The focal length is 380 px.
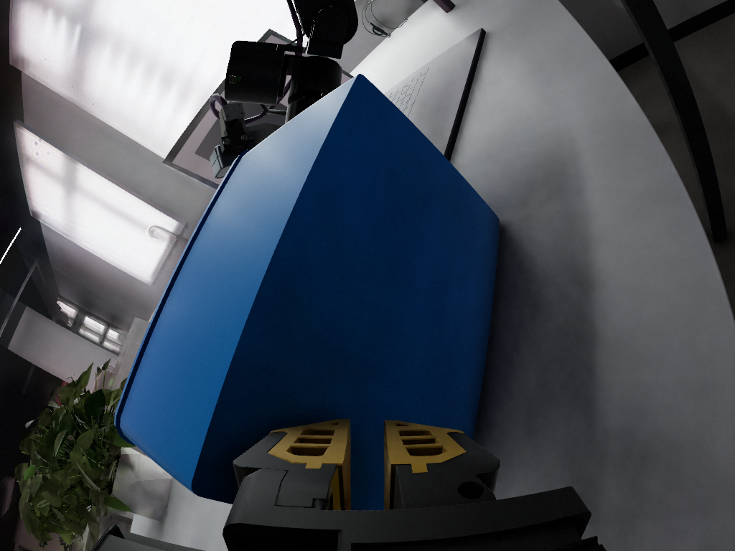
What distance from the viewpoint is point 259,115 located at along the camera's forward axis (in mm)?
459

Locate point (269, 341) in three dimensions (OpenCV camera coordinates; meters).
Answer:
(-0.036, 0.024, 0.134)

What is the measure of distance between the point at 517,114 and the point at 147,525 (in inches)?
41.56

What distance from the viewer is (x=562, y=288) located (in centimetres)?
21.1

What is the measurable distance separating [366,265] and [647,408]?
0.153 meters

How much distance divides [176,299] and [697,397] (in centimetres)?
28.2

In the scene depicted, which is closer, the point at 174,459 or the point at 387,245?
the point at 174,459

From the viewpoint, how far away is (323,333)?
0.151 meters

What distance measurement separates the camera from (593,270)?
197 millimetres

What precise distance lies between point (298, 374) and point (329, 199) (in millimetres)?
77

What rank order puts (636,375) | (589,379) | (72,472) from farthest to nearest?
(72,472), (589,379), (636,375)

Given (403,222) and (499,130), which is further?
(499,130)

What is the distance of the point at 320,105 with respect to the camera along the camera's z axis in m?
0.211

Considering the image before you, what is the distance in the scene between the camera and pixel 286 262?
14.5cm

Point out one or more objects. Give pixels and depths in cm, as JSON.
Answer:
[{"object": "green plant", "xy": [124, 481], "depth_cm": 54.8}]

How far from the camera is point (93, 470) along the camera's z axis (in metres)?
0.436

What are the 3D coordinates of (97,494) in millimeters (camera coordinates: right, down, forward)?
(-477, 387, 471)

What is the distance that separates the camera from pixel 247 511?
5.9 centimetres
